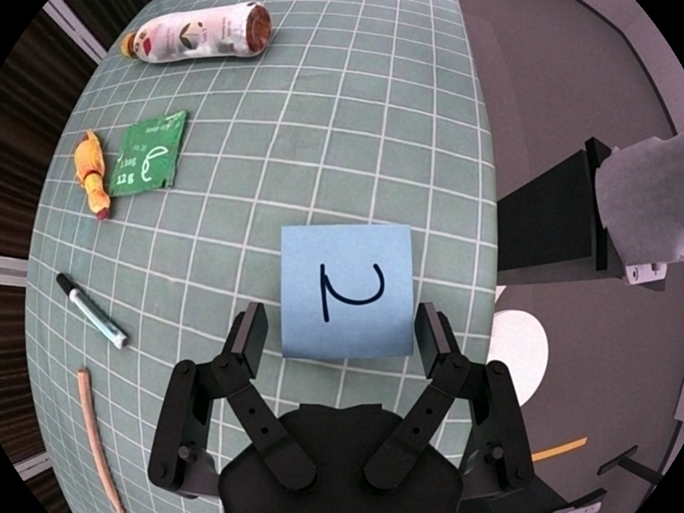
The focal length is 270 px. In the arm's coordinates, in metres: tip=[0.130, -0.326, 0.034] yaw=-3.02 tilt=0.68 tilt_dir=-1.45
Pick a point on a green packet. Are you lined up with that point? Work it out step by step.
Green packet: pixel (139, 169)
Where the gripper would land if lowered vertically: (341, 303)
Offset right in the image ≈ -0.202 m
Offset up in the image ≈ 0.121 m
Image right, in the arm's axes = (cos(yaw), sin(yaw)) = (cos(-3.02), sin(-3.02)) = (-0.993, -0.121)
Image up, in the arm's axes = (-sin(yaw), cos(yaw)) = (0.121, -0.993)
Move = offset right * image right + offset up * image up = -0.202 * (-0.993, -0.121) + 0.121 * (0.121, -0.993) = (0.215, -0.096) m
Target = tip + move = (0.130, -0.326) + (0.215, -0.096) = (0.345, -0.422) m
Length of the move = sqrt(0.215^2 + (-0.096)^2) = 0.235 m
Lined up (within 0.02 m)? 0.235 >= 0.02, so no
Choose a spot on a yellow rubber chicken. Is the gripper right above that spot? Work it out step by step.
Yellow rubber chicken: pixel (93, 159)
Where the gripper would land if lowered vertically: (341, 303)
Offset right in the image ≈ -0.265 m
Offset up in the image ≈ 0.135 m
Image right, in the arm's axes = (cos(yaw), sin(yaw)) = (cos(-3.02), sin(-3.02)) = (-0.993, -0.121)
Image up, in the arm's axes = (-sin(yaw), cos(yaw)) = (0.121, -0.993)
Move = offset right * image right + offset up * image up = -0.265 * (-0.993, -0.121) + 0.135 * (0.121, -0.993) = (0.279, -0.102) m
Target = tip + move = (0.130, -0.326) + (0.279, -0.102) = (0.409, -0.428) m
Length of the move = sqrt(0.279^2 + (-0.102)^2) = 0.297 m
Lined up (within 0.02 m)? 0.297 >= 0.02, so no
